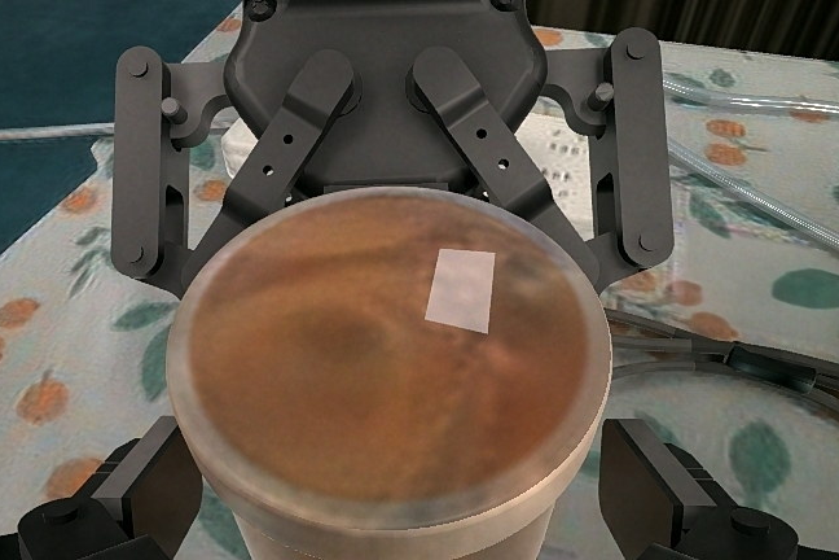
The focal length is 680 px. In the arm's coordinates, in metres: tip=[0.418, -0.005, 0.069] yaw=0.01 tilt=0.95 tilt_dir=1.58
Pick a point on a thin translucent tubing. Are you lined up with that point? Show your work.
Thin translucent tubing: pixel (798, 221)
Spot straight below the gripper: (398, 512)
Offset right in the picture ≈ 0.213 m
Offset up in the picture ≈ 0.201 m
Picture right, in the arm's axes = (cos(yaw), sin(yaw)) = (cos(0.01), sin(0.01)) = (1.000, 0.010)
Picture up, in the arm's axes = (-sin(yaw), cos(yaw)) = (-0.010, 1.000)
Move = offset right × picture right + offset up × picture up = 0.213 × (1.000, 0.010) + 0.201 × (-0.010, 1.000) = (0.211, 0.203) m
Target = tip + move = (0.418, -0.005) + (0.211, 0.203) = (0.629, 0.198) m
Distance to move = √(0.211² + 0.203²) = 0.293 m
Lined up (within 0.02 m)? 0.293 ≥ 0.02, so no
